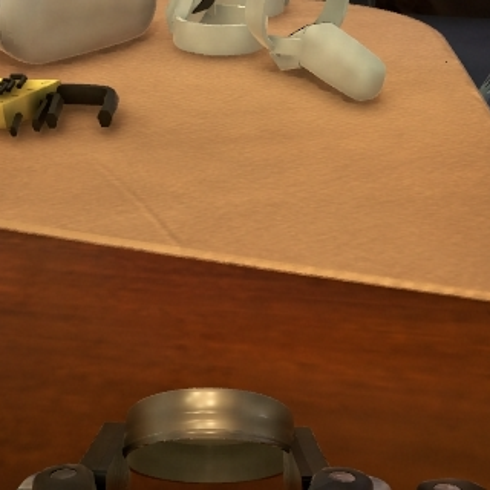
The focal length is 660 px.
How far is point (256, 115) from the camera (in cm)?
49.4
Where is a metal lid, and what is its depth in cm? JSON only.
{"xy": [241, 450], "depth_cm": 18.5}
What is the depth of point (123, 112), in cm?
49.3
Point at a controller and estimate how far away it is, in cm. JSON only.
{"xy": [346, 58], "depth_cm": 50.9}
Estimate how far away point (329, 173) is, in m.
0.412
